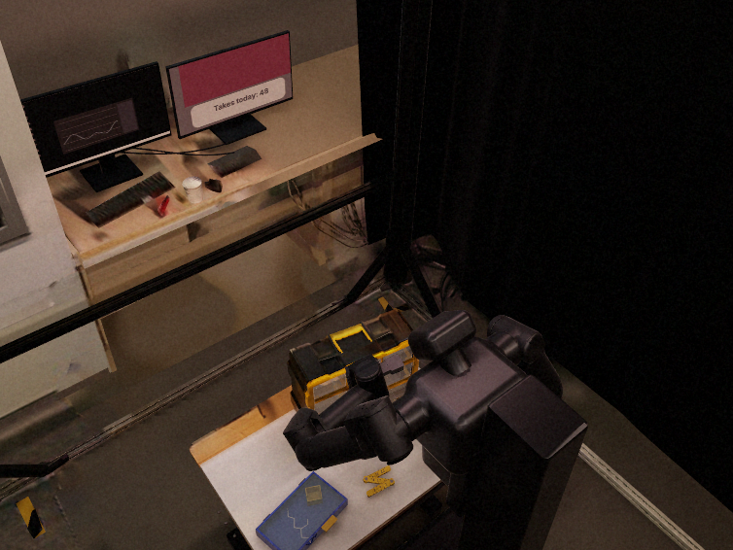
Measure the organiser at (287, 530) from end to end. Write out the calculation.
Physical size: about 24.9 cm
Edge pixels: (271, 548), (333, 487)
Size in the image = sqrt((333 - 271)^2 + (548 - 487)^2) = 87 px
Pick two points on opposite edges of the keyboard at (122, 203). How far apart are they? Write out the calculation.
Physical size: about 37.0 cm
Edge pixels: (91, 221), (168, 178)
Size in the image = sqrt((168 - 91)^2 + (221 - 178)^2) = 88 px
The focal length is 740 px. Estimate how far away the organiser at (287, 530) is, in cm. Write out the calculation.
Depth = focal length * physical size / size in the image = 740 * 24.9 / 87 = 211.8 cm
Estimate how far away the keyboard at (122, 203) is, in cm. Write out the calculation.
Depth = focal length * physical size / size in the image = 740 * 37.0 / 88 = 311.1 cm
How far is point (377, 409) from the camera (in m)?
1.684
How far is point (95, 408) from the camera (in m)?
3.185
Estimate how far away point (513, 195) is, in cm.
318.3
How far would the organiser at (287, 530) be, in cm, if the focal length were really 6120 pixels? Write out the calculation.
Depth = focal length * physical size / size in the image = 6120 * 24.9 / 87 = 1751.6 cm
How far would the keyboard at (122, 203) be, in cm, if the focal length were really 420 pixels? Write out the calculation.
Depth = focal length * physical size / size in the image = 420 * 37.0 / 88 = 176.6 cm
